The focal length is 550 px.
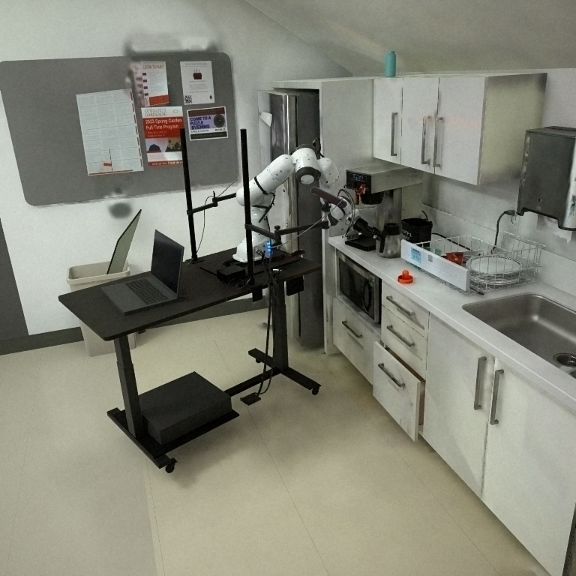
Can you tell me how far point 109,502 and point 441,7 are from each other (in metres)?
2.679

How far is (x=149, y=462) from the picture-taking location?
2.843 meters

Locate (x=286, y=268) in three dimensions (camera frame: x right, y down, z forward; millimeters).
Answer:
(-10, -97, 2794)

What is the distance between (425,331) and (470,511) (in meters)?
0.816

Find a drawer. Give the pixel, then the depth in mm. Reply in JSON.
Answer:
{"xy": [397, 337], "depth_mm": 2846}

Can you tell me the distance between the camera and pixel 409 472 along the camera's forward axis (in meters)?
2.684

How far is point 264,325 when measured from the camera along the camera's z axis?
14.149 feet

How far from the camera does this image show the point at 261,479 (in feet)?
8.806

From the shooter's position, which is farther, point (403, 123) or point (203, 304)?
point (403, 123)

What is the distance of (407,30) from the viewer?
2799 mm

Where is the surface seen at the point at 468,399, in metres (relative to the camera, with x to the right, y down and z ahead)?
(0.759, 0.469, 2.315)

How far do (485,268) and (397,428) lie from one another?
99.7 centimetres

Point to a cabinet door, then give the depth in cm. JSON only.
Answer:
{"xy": [467, 400], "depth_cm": 232.2}

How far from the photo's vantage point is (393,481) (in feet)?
8.634

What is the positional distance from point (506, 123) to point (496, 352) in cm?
105.8

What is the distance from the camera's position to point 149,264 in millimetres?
4176

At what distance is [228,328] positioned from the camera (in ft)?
14.043

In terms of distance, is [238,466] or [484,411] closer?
[484,411]
